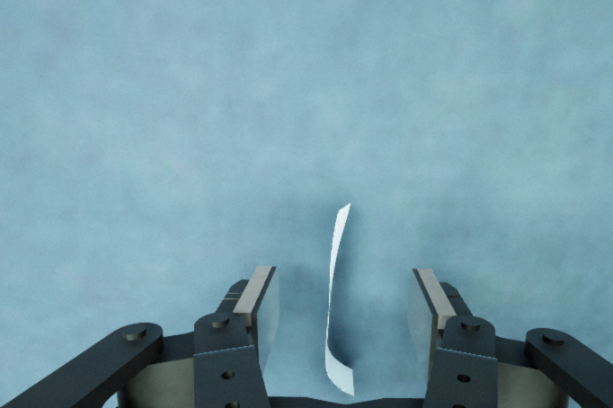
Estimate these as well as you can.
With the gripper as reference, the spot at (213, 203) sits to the left.
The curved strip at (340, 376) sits 0.039 m from the gripper's fingertips.
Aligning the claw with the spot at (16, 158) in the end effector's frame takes 0.118 m left and 0.045 m up.
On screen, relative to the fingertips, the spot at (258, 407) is lower.
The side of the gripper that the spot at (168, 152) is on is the left.
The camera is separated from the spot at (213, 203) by 0.165 m.
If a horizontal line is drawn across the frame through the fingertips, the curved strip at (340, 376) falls below it.
